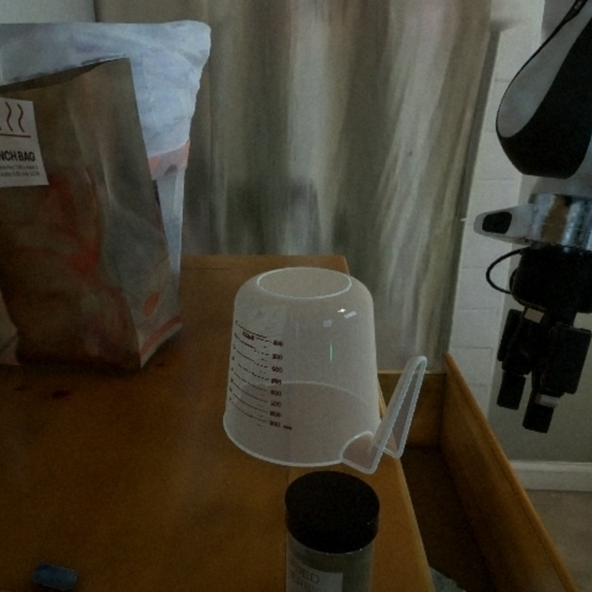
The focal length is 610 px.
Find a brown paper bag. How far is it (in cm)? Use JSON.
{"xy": [58, 246], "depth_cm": 55.4}
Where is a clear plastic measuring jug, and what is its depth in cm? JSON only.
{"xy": [323, 345], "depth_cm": 42.6}
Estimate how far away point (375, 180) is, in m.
1.36
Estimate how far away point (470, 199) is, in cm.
147.3
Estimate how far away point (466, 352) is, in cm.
161.1
